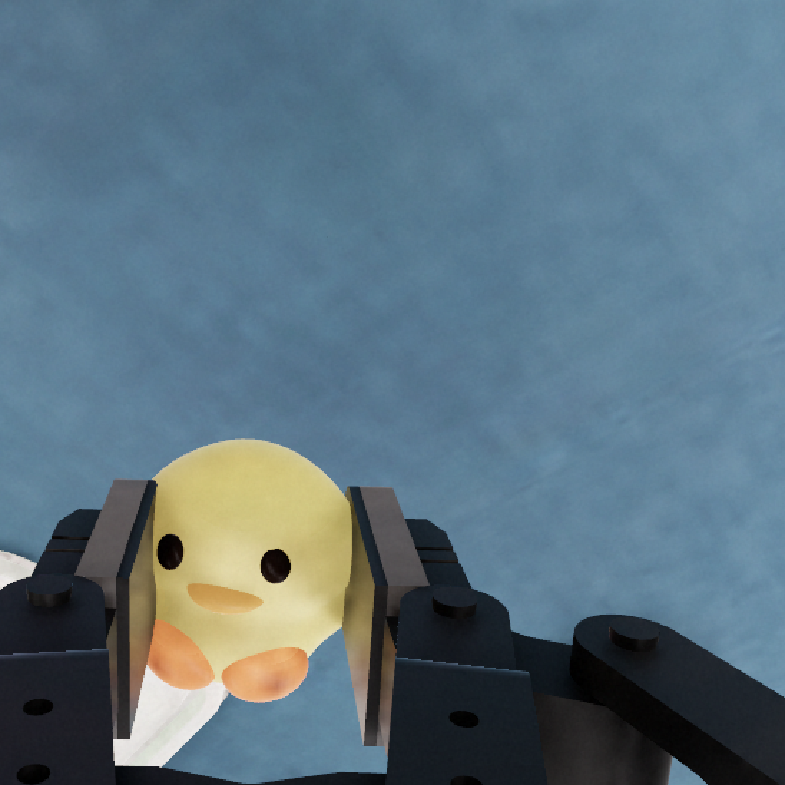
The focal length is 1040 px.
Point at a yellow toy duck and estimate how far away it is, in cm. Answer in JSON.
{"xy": [224, 539], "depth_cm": 14.4}
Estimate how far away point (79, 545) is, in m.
0.141
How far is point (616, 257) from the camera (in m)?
0.274
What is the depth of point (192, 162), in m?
0.259
